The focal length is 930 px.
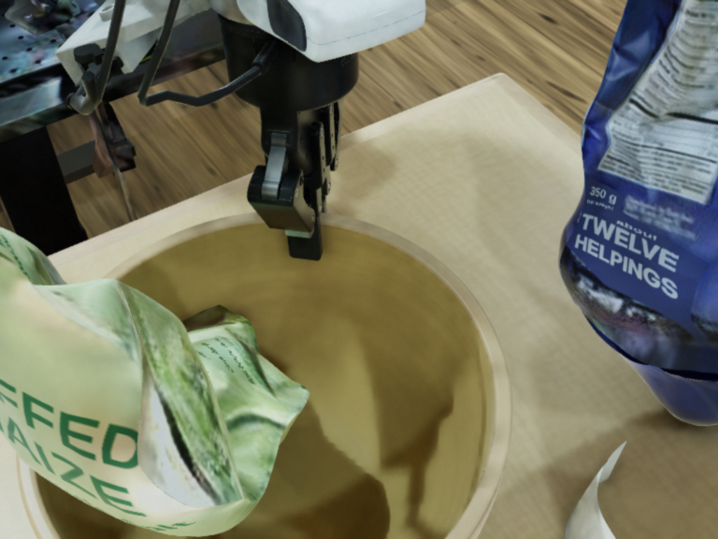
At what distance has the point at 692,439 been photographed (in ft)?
2.16

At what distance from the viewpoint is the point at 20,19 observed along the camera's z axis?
97.1 centimetres

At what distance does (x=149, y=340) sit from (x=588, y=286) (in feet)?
0.99

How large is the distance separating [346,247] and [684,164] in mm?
216

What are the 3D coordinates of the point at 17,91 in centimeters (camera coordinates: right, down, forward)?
(-33.5, -17.5, 91.5)

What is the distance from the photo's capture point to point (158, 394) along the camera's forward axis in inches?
15.70

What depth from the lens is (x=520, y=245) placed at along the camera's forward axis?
78.8 cm

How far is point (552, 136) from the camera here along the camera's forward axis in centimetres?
88.1

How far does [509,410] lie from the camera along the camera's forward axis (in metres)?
0.51

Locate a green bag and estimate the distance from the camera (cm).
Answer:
[193,459], 40.9 cm

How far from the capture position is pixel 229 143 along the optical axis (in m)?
2.09

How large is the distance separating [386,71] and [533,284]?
1577mm

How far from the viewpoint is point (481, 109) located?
0.91 metres

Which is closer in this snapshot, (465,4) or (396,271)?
(396,271)

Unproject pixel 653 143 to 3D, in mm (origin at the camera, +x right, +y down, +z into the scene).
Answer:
(178, -76, 562)

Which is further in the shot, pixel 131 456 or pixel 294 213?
pixel 294 213

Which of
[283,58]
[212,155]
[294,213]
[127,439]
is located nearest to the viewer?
[127,439]

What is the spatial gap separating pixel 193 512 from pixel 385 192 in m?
0.47
